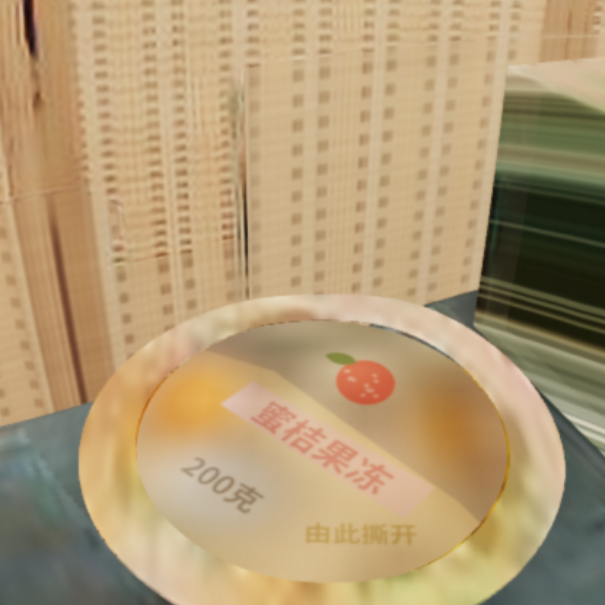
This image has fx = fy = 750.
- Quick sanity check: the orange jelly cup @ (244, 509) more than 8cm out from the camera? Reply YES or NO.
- YES
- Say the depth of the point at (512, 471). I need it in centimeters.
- Its depth is about 13.1cm.
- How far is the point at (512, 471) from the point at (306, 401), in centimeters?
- ~4.2cm
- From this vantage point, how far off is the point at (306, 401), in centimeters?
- The point at (306, 401) sits about 14.7cm away.
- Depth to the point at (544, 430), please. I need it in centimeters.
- Looks like 14.0cm.
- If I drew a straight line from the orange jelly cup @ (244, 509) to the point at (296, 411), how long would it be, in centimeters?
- roughly 2.6cm
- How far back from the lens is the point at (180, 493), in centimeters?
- The depth is 12.8cm.
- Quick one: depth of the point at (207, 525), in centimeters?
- Maybe 12.2cm.
